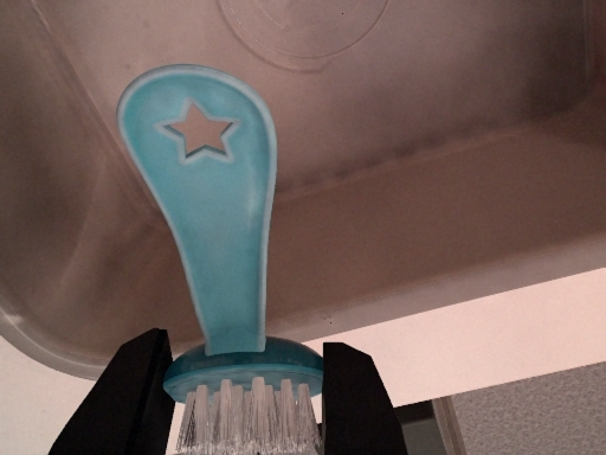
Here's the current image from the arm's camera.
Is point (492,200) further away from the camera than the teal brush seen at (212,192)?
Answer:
yes
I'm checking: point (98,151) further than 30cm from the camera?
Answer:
no
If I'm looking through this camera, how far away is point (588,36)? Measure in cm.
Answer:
about 19.4cm
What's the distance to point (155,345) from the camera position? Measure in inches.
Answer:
about 5.1in
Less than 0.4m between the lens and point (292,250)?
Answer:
yes
